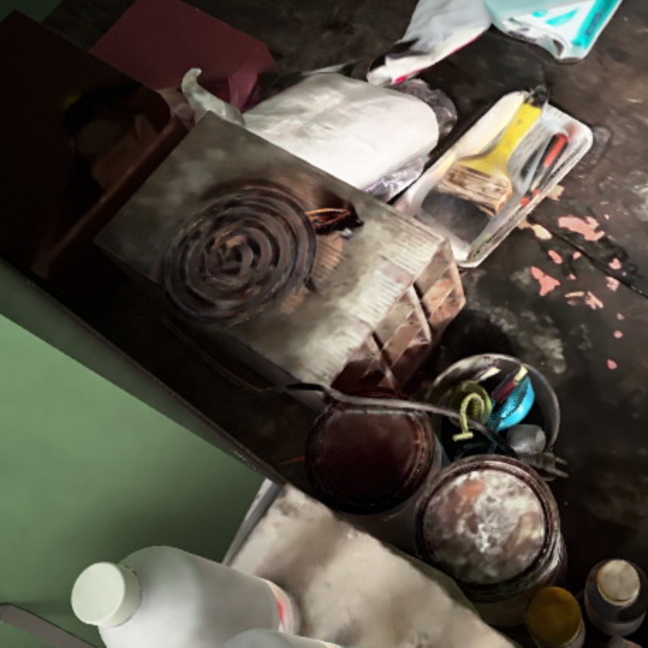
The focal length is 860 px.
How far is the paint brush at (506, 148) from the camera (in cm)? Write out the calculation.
Physical span: about 18.1 cm
Endpoints: (443, 226), (548, 98)
Apparent span = sqrt((548 - 443)^2 + (226 - 98)^2) = 166 px
Depth = focal length * physical span / apparent span = 860 * 18.1 / 166 = 93.8 cm
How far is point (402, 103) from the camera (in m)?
0.940
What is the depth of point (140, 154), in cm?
94.5
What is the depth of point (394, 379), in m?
0.843
